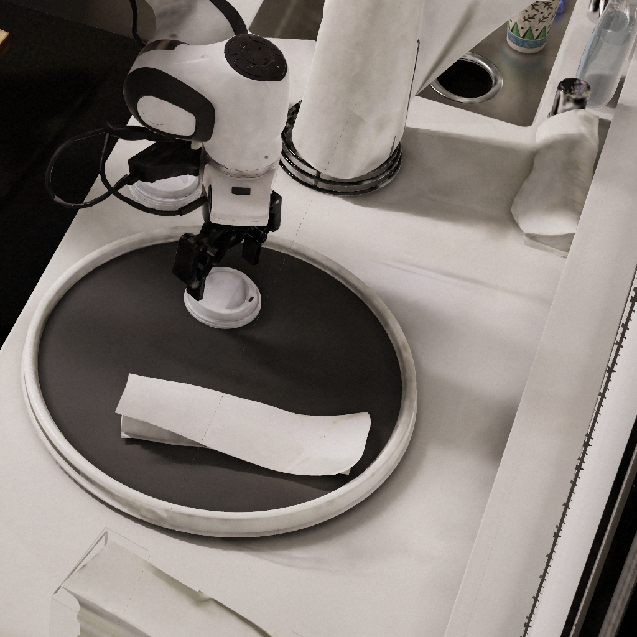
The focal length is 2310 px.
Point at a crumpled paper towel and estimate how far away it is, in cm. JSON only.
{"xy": [550, 208], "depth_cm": 289.0}
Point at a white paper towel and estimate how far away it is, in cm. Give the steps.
Location: (273, 447)
Edge pixels: (116, 408), (364, 448)
Size in pixels = sqrt((364 - 116)^2 + (448 - 408)^2) = 251 px
True size ≈ 28.0 cm
Distance = focal length * true size / size in pixels = 2310 * 28.0 / 251 = 257.7 cm
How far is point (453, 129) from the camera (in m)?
3.024
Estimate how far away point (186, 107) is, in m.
2.465
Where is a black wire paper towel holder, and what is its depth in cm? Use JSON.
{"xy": [392, 160], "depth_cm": 293.8}
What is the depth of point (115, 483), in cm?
249.8
